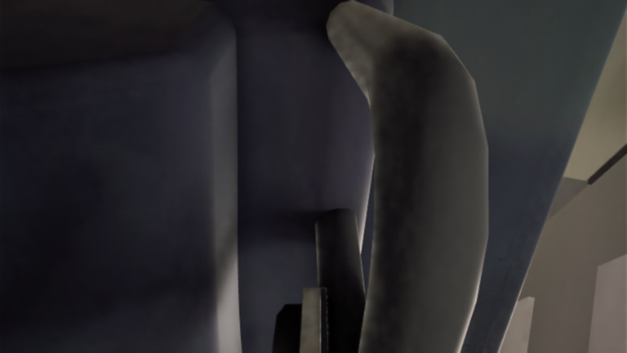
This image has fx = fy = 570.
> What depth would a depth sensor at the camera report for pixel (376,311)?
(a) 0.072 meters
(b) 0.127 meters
a
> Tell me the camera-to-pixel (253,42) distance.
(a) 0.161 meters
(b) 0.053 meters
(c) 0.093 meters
a
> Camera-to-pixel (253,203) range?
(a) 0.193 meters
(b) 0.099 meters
a
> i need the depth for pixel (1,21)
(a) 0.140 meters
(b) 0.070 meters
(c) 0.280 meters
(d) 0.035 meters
a
